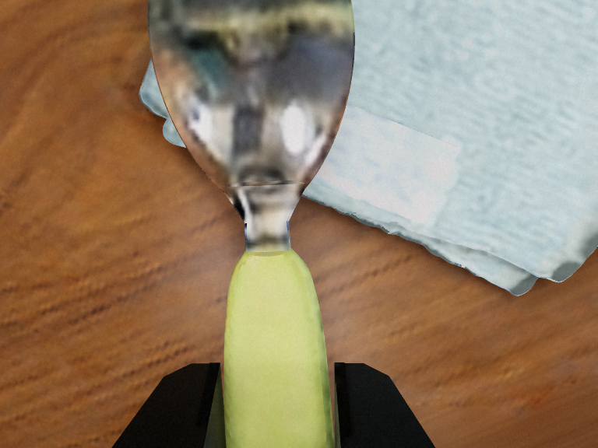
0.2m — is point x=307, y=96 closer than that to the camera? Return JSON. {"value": true}
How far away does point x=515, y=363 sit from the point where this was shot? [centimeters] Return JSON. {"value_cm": 18.1}
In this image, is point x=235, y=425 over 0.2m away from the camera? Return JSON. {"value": false}
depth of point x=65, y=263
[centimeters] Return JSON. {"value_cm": 17.0}
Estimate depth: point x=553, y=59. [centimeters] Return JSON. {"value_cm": 13.6}
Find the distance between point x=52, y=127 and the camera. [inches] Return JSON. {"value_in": 6.2}
